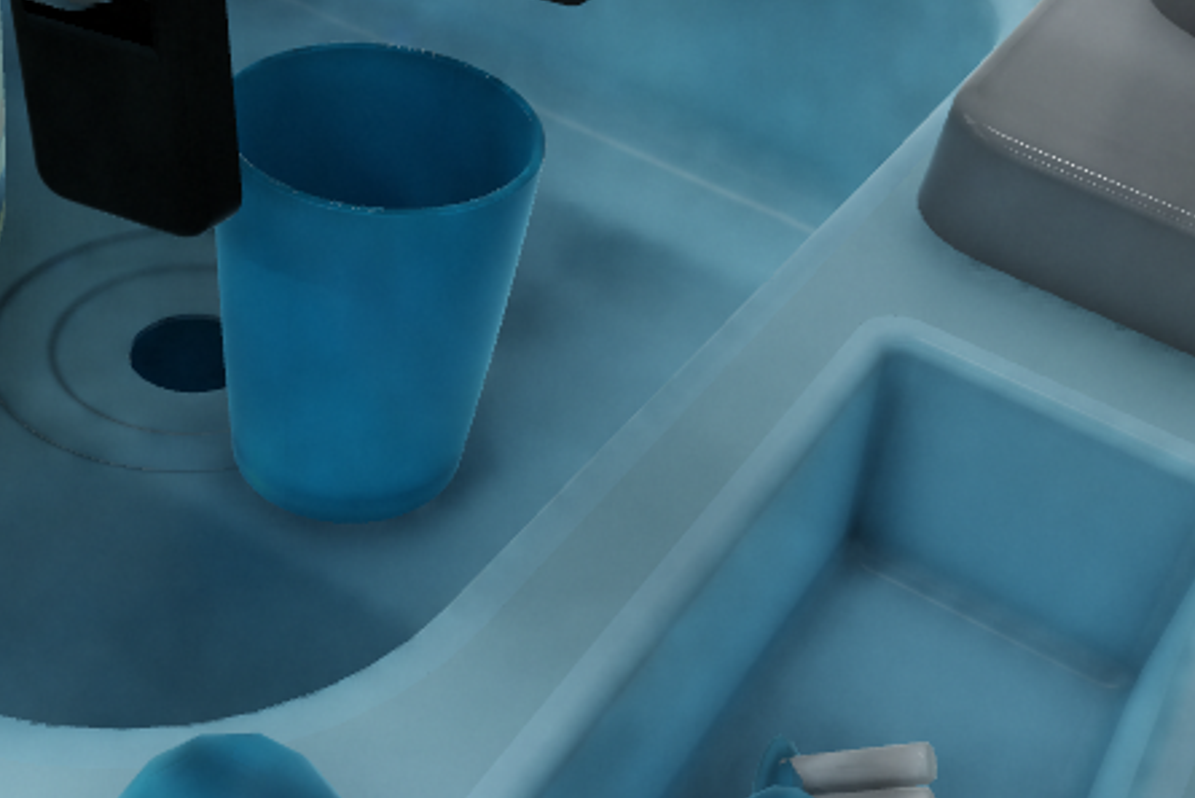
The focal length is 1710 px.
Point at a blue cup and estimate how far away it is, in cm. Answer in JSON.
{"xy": [379, 315], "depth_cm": 20.2}
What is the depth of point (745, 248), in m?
0.297
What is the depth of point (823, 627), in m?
0.182
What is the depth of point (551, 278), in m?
0.279
